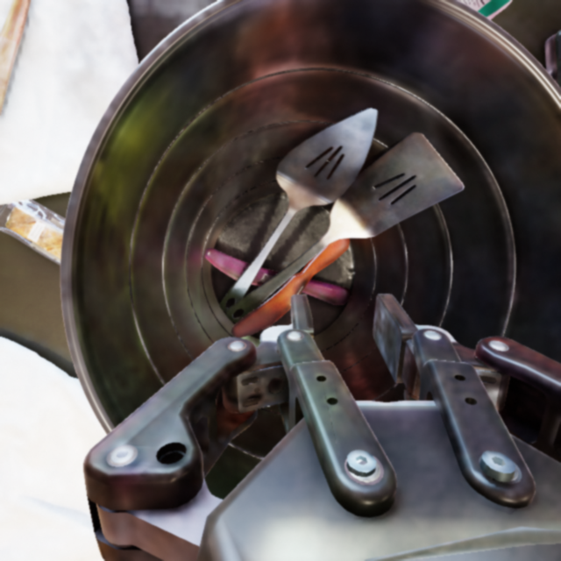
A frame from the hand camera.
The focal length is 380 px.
Input: between the silver slotted turner located at (358, 200) and the purple knife located at (331, 296) which is further from camera
Output: The purple knife.
Input: between the pointed cake server located at (303, 195) and the point at (312, 546) which is further from camera
Output: The pointed cake server located at (303, 195).
Input: between the point at (251, 223) and the point at (400, 518) which is further from camera
Output: The point at (251, 223).
Input: between the point at (296, 67) and the point at (495, 506) which is further from camera
Output: The point at (296, 67).
Input: between the point at (557, 99) and the point at (315, 333) which is further from camera
Output: The point at (315, 333).
